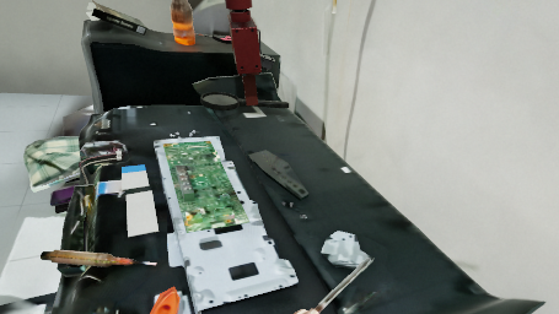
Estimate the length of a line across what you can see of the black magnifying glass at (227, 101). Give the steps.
Physical size ≈ 8.8 cm
Edges: (200, 101), (245, 101)
Apparent size = 245 - 200 = 45 px
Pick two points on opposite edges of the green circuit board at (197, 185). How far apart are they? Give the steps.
Physical size ≈ 7.8 cm
Edges: (175, 191), (228, 177)
Apparent size = √((228 - 175)² + (191 - 177)²) = 55 px
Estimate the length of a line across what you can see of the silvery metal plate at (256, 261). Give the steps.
Physical size ≈ 12.1 cm
Edges: (167, 241), (250, 200)
Apparent size = √((250 - 167)² + (241 - 200)²) = 93 px
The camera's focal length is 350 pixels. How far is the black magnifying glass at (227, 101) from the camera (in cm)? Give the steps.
Depth = focal length × physical size / apparent size = 350 × 8.8 / 45 = 68.4 cm
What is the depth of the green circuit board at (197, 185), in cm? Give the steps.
Depth = focal length × physical size / apparent size = 350 × 7.8 / 55 = 49.6 cm
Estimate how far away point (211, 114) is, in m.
0.752
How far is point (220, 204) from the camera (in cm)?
47.5
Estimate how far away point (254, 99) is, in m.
0.719
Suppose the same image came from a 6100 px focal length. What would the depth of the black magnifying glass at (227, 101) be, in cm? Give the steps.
Depth = focal length × physical size / apparent size = 6100 × 8.8 / 45 = 1192.9 cm
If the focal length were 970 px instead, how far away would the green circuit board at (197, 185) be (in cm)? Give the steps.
Depth = focal length × physical size / apparent size = 970 × 7.8 / 55 = 137.6 cm
